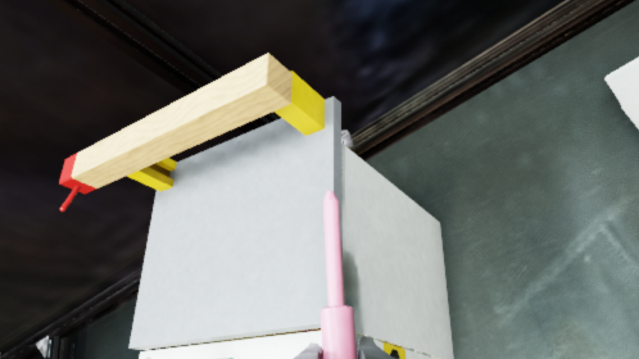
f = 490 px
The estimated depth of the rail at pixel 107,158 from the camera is 0.301 m.
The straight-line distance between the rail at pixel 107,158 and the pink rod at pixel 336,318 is 0.194 m.
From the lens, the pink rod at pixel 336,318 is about 0.180 m away.
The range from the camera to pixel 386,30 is 0.369 m.
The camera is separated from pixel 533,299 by 0.319 m.
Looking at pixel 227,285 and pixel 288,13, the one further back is pixel 288,13.
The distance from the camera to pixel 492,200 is 0.363 m.
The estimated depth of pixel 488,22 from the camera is 0.383 m.
